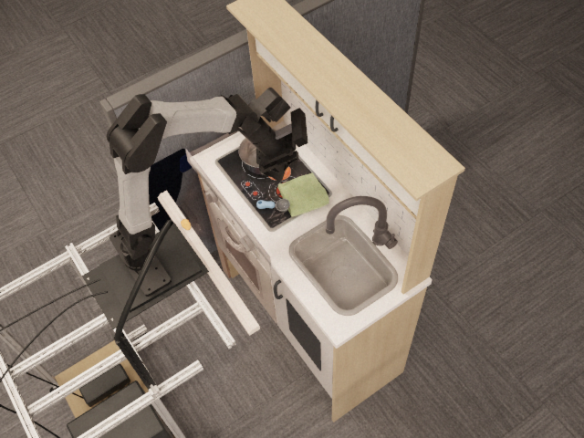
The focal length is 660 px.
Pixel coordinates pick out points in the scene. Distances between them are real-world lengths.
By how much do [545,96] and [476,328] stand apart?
1.095 metres

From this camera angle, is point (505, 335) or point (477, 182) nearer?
point (505, 335)

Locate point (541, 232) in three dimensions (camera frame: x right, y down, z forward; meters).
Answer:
(0.886, 0.047, 2.347)

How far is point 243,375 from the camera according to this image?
6.915 ft

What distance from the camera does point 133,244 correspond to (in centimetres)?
147.8

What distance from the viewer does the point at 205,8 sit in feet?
10.098

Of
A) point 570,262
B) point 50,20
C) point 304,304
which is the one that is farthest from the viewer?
point 50,20

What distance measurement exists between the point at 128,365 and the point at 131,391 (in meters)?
0.327

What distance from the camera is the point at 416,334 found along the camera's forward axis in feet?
7.079

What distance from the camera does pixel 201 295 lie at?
5.089 ft

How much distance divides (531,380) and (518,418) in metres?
0.130

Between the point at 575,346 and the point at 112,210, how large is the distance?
167.7 cm

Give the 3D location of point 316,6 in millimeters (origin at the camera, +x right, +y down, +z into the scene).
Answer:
(65, -570, 1776)

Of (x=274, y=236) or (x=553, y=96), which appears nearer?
(x=274, y=236)

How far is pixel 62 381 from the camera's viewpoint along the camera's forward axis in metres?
2.030

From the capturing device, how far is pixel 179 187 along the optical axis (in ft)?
6.459

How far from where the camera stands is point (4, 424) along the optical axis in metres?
2.055

